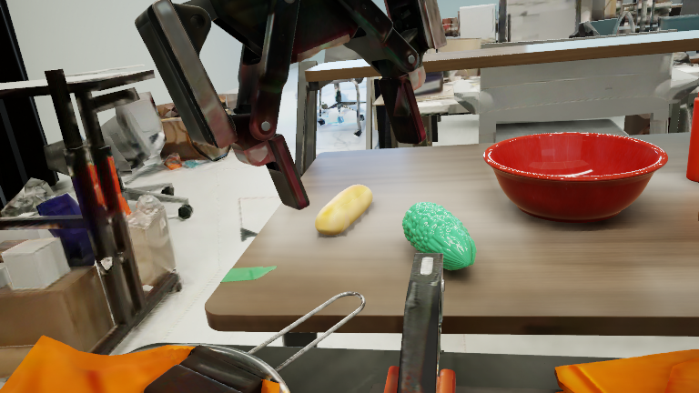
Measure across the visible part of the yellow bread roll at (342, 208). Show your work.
Physical size ≈ 3.1 cm
Endpoints: (333, 198), (353, 221)
Size in pixels = √((353 - 333)² + (221 - 198)²) = 30 px
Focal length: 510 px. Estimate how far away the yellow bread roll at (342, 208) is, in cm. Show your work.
Distance = focal length · physical size / size in pixels = 510 · 3.1 / 30 = 52.7 cm
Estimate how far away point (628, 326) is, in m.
0.33
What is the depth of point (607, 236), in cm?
42.9
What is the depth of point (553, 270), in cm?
38.5
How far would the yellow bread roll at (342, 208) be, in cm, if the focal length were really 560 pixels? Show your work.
Distance = focal length · physical size / size in pixels = 560 · 3.1 / 30 = 57.9 cm
